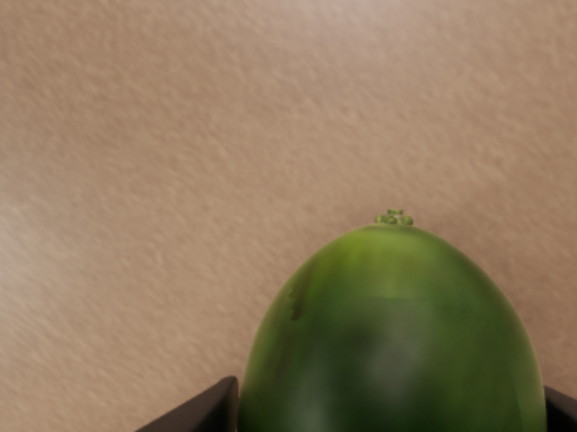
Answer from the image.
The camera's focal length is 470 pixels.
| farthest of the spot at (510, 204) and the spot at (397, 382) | spot at (510, 204) |
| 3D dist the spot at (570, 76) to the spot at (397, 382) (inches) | 3 |
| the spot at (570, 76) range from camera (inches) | 4 |
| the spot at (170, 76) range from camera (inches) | 5 |
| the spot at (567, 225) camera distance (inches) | 4 |
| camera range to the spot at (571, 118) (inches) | 4 |
